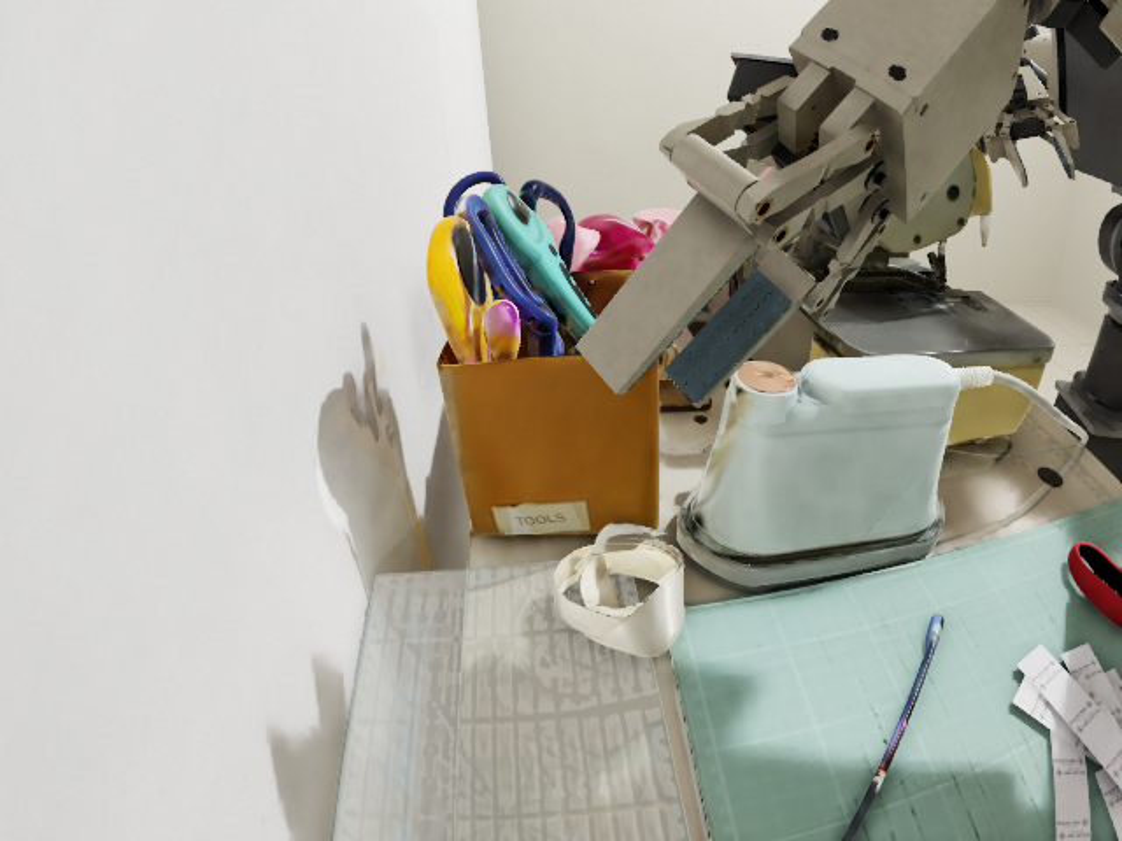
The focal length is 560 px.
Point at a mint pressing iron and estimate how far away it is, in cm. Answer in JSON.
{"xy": [854, 421], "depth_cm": 26.0}
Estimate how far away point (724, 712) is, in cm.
23.1
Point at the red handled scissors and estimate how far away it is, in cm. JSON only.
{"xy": [1105, 589], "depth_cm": 21.9}
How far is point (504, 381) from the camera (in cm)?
27.6
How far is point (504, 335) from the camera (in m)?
0.27
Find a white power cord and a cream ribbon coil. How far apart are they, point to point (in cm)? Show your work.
White power cord: pixel (1058, 414), depth ≈ 27.5 cm
Cream ribbon coil: pixel (647, 622), depth ≈ 26.1 cm
Offset in the image plane ≈ 31.5 cm
Depth offset = 27.5 - 26.1 = 1.4 cm
Straight-line distance = √(offset in the image plane² + depth offset²) = √(31.5² + 1.4²) = 31.5 cm
